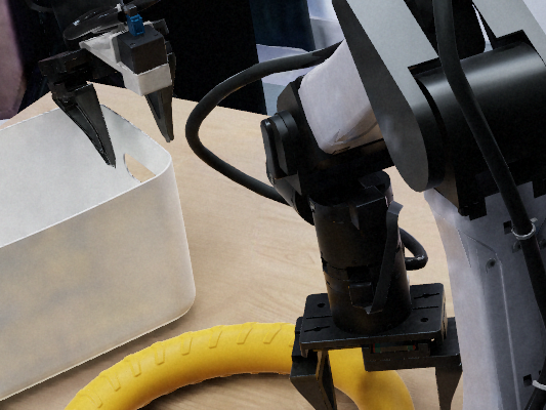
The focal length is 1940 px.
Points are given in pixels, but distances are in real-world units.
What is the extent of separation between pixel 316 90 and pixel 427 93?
0.697 ft

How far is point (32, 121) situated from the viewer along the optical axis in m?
1.68

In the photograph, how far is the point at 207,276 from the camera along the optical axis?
1.69 meters

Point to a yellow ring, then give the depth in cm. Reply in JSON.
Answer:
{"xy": [248, 347], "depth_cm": 152.5}

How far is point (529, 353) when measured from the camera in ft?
3.62

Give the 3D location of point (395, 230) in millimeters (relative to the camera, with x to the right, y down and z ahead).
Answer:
(82, 17, 1288)

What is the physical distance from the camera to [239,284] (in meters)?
1.67

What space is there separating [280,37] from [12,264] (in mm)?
1893

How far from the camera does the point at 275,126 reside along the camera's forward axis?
1279 millimetres

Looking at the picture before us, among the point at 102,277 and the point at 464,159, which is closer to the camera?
the point at 464,159

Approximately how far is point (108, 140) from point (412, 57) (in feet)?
2.03

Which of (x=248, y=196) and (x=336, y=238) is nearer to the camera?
(x=336, y=238)

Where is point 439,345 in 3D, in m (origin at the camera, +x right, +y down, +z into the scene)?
(0.116, 0.098, 1.346)

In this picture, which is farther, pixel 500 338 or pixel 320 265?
pixel 320 265

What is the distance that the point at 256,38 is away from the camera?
3362 mm

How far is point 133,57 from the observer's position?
1526mm

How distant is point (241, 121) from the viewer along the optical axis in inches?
76.26

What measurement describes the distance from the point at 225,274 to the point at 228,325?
149 mm
